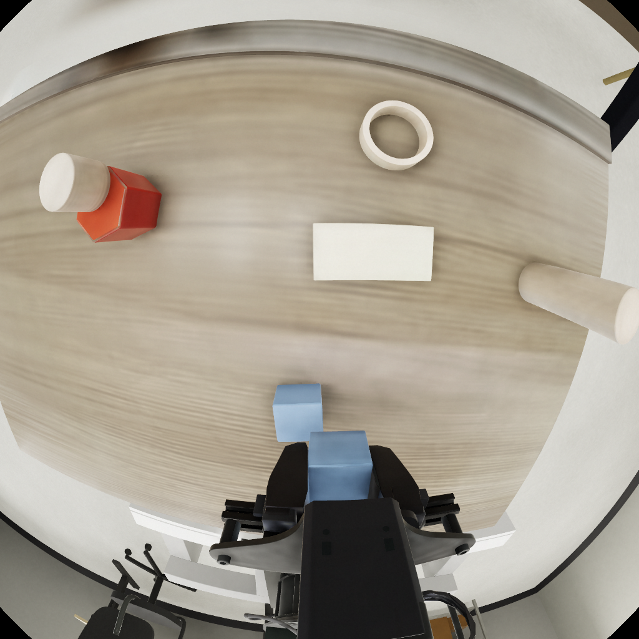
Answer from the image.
the short cylinder seen at (x=60, y=188)/pixel (x=502, y=139) farther from lens - Pixel (x=502, y=139).
the blue cube seen at (x=296, y=419) or the tall wooden cylinder seen at (x=613, y=302) farther away - The blue cube.
camera range to the white arch block seen at (x=342, y=250) - 141 millimetres.
depth reading for the red hexagonal block seen at (x=132, y=201) - 127 millimetres.
pixel (x=481, y=367) depth estimate - 190 millimetres.
estimated depth of pixel (x=240, y=440) - 207 millimetres.
pixel (x=266, y=336) observed depth - 183 millimetres.
